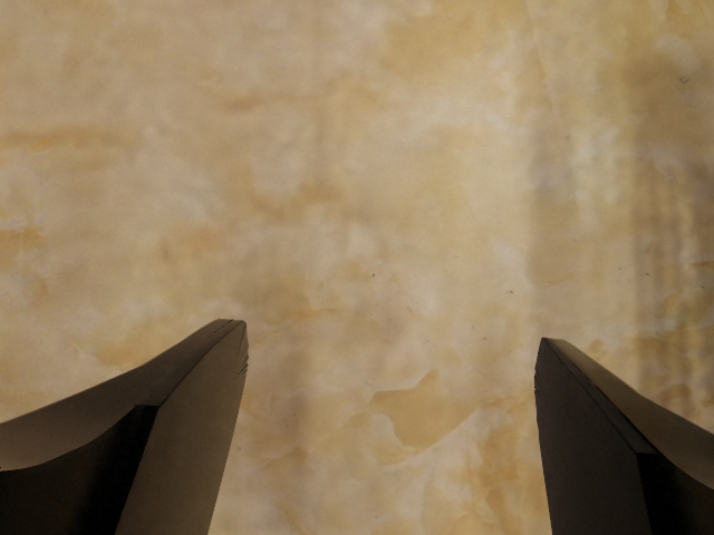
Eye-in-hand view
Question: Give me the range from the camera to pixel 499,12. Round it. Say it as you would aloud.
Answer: thirty-six centimetres

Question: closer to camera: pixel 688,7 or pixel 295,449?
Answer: pixel 295,449

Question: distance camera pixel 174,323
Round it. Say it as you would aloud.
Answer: thirty-one centimetres

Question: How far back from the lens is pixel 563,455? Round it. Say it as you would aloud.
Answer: twelve centimetres

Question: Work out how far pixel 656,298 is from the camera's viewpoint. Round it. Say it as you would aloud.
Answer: thirty-one centimetres

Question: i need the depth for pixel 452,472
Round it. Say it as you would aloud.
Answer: twenty-nine centimetres

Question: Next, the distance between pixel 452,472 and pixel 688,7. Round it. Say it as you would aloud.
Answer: twenty-five centimetres

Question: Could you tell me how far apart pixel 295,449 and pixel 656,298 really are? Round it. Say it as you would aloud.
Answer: seventeen centimetres

